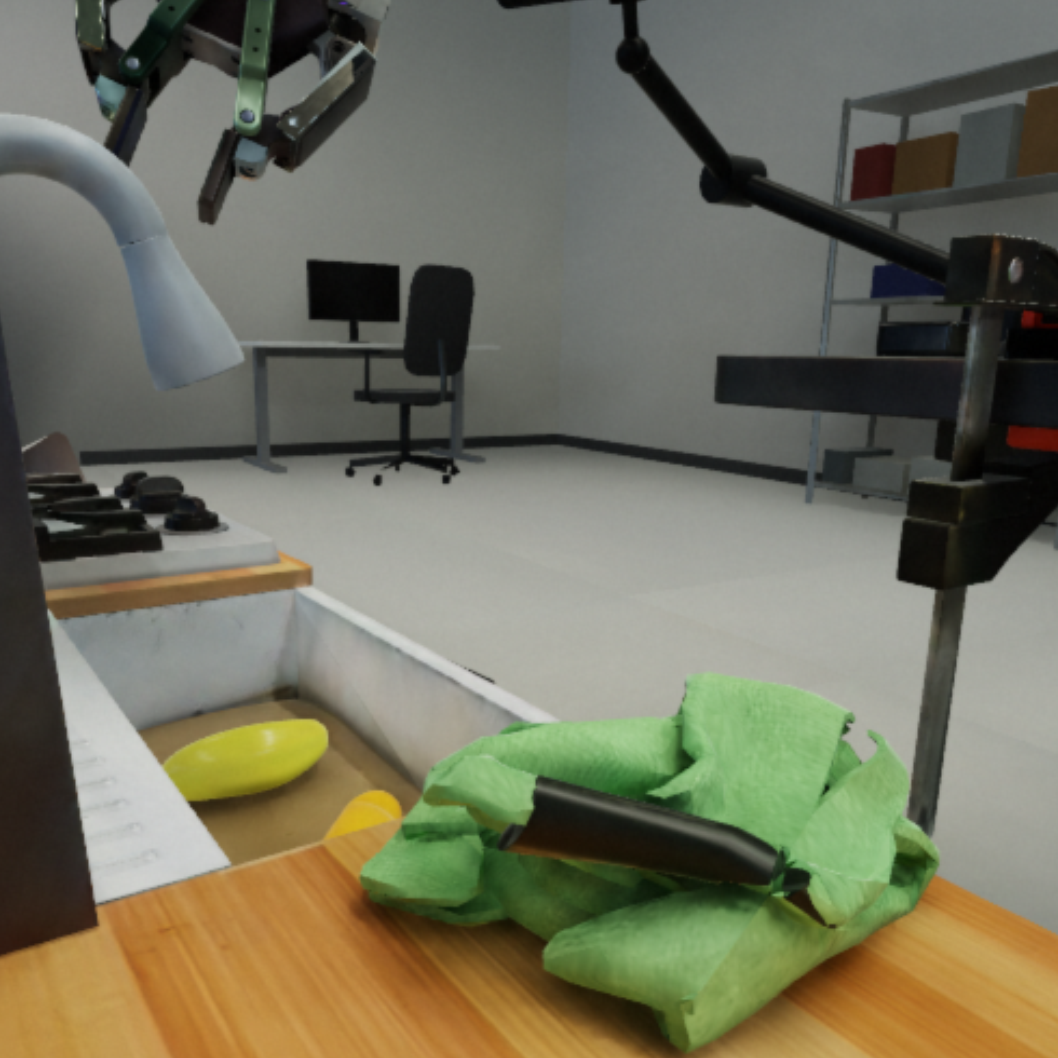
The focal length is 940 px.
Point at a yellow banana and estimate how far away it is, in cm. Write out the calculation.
Location: (270, 748)
Edges: (239, 727), (255, 792)
Size in pixels = sqrt((255 - 239)**2 + (792 - 727)**2) = 67 px
True size ~ 3.3 cm
Depth = focal length * true size / size in pixels = 940 * 3.3 / 67 = 46.3 cm
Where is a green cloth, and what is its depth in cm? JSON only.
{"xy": [713, 856], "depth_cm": 19.6}
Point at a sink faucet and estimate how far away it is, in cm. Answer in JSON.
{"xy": [175, 305], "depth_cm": 36.2}
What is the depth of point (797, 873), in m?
0.201
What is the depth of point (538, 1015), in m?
0.202
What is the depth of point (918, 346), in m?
0.541
